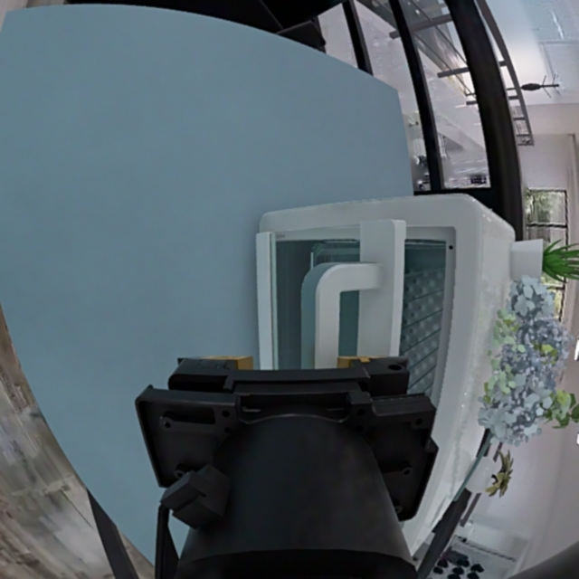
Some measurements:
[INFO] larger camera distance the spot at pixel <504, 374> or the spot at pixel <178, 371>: The spot at pixel <504, 374>.
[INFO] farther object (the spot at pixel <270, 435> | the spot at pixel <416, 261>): The spot at pixel <416, 261>.
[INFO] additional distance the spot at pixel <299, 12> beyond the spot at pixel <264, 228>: 26.2 cm.
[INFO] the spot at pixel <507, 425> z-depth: 18.4 cm.
